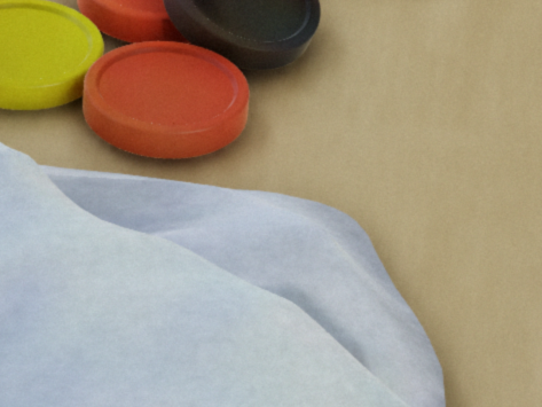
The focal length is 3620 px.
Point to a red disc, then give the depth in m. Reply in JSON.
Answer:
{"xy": [132, 102], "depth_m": 0.699}

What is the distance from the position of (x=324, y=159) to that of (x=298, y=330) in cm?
12.9

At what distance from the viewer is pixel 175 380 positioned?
558 mm

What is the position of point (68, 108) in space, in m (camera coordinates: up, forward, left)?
(0.019, 0.707, 0.040)

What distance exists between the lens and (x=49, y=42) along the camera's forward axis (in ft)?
2.35

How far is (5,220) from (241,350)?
48 millimetres

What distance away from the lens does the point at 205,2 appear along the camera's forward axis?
719mm

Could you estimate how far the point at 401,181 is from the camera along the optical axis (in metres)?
0.69

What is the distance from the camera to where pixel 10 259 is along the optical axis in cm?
57.5

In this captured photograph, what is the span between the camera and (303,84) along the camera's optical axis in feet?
2.36

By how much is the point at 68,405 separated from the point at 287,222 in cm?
10.1

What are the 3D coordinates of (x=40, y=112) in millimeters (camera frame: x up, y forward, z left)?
(18, 705, 45)

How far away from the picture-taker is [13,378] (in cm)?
55.6

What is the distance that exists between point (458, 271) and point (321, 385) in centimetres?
11.1

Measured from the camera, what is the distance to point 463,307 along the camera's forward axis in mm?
663
